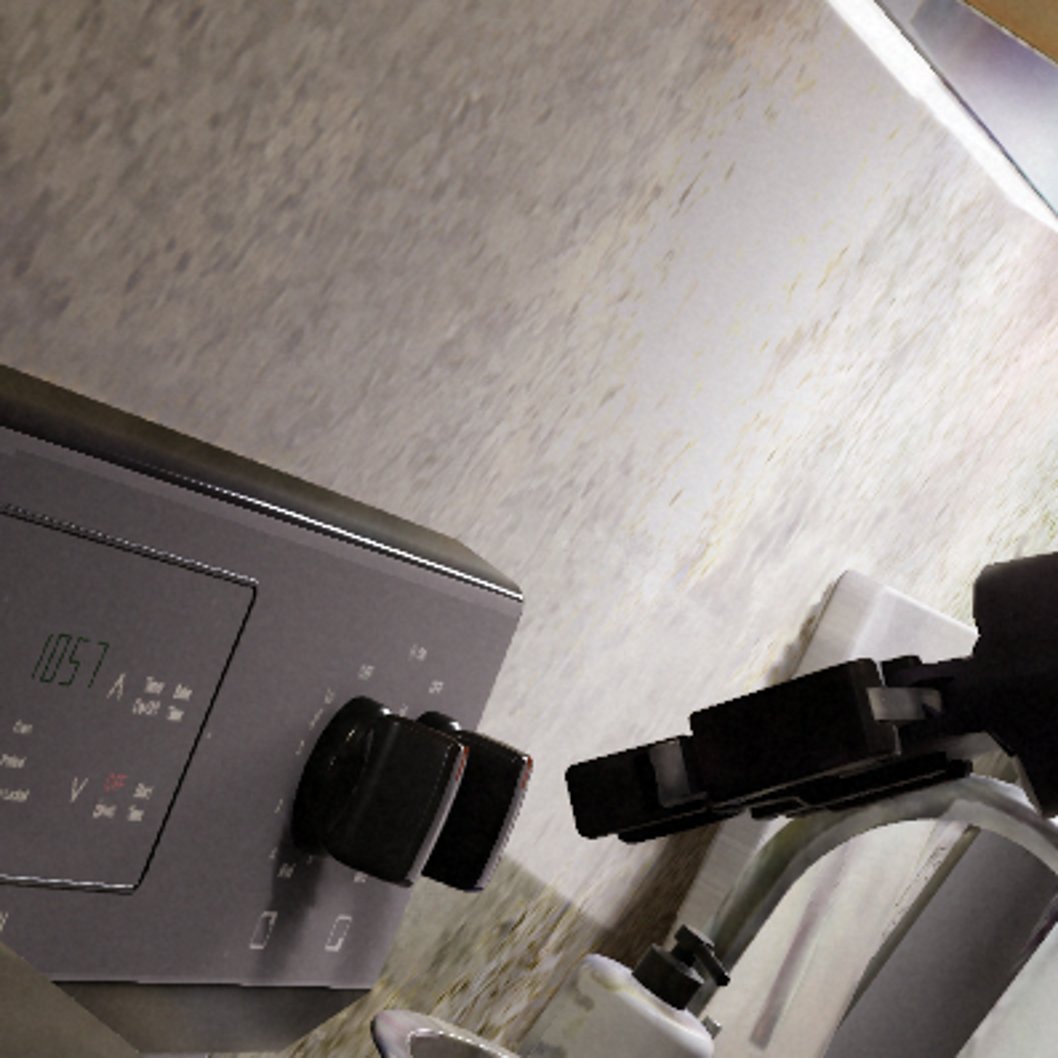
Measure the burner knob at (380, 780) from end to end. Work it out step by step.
True size ≈ 4.6 cm
Opposite edges: (343, 863), (408, 720)
Size in the image = √((408 - 343)² + (863 - 720)²) = 157 px
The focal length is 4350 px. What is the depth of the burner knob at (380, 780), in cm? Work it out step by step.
Depth = focal length × true size / size in the image = 4350 × 4.6 / 157 = 127.5 cm
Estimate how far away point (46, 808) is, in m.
1.104
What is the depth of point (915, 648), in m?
2.325
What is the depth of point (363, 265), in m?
1.386
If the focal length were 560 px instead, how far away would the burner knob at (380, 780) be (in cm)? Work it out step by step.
Depth = focal length × true size / size in the image = 560 × 4.6 / 157 = 16.4 cm
